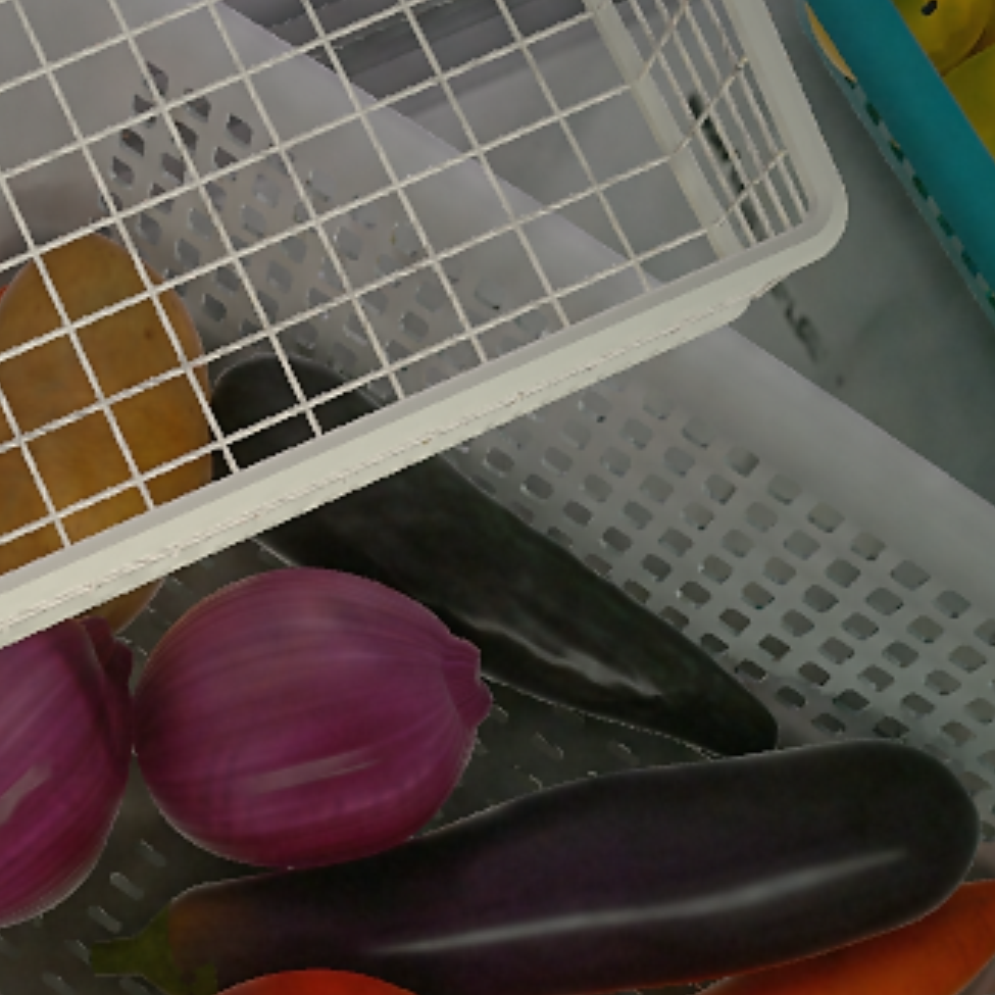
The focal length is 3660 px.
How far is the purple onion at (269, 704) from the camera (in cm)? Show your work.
Actual size ≈ 7.0 cm
Endpoints: (156, 648), (449, 795)
Apparent size = √((449 - 156)² + (795 - 648)²) = 328 px
Distance = focal length × actual size / apparent size = 3660 × 7.0 / 328 = 78.1 cm
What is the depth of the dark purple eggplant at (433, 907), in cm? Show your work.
Actual size ≈ 19.4 cm
Endpoints: (89, 957), (979, 830)
Apparent size = √((979 - 89)² + (957 - 830)²) = 899 px
Distance = focal length × actual size / apparent size = 3660 × 19.4 / 899 = 79.0 cm
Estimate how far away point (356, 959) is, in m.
0.788
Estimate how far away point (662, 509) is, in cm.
79.1
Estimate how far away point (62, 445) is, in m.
0.786
